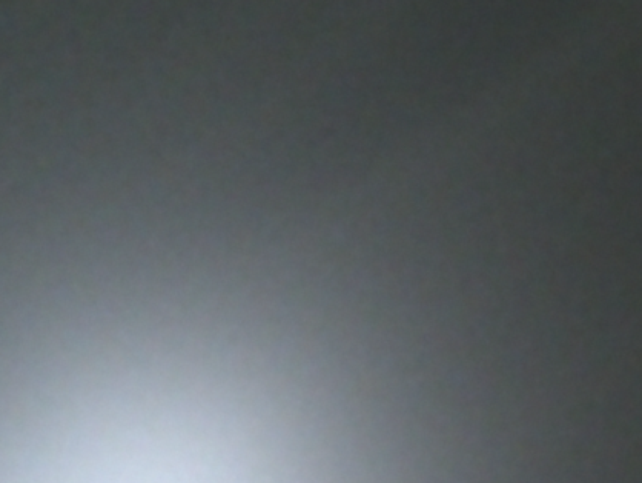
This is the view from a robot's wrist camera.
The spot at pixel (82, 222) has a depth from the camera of 12.5 centimetres.
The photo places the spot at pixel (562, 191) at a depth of 11.6 centimetres.
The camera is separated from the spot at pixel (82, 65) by 12.7 centimetres.
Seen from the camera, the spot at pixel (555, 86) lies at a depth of 11.7 centimetres.
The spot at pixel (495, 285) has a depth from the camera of 11.6 centimetres.
